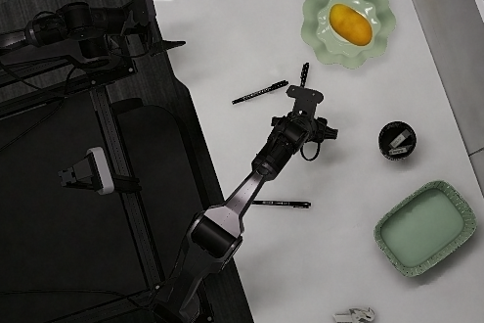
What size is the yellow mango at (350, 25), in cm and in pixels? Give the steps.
Actual size ≈ 11.7 cm
Edges: (330, 11), (371, 39)
Size in pixels = sqrt((371 - 330)^2 + (39 - 11)^2) = 50 px
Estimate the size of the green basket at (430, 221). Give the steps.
Actual size ≈ 21.6 cm
Edges: (387, 256), (464, 198)
Size in pixels = sqrt((464 - 387)^2 + (256 - 198)^2) = 96 px
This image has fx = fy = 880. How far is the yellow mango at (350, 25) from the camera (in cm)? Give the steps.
Depth = focal length * actual size / size in pixels = 880 * 11.7 / 50 = 205.9 cm
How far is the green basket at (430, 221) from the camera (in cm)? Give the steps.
Depth = focal length * actual size / size in pixels = 880 * 21.6 / 96 = 198.0 cm
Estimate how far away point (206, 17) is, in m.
2.127
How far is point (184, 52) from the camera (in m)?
2.122
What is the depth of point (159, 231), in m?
2.635
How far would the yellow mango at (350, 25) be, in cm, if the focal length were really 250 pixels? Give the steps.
Depth = focal length * actual size / size in pixels = 250 * 11.7 / 50 = 58.5 cm
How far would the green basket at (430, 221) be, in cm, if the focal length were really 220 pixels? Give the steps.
Depth = focal length * actual size / size in pixels = 220 * 21.6 / 96 = 49.5 cm
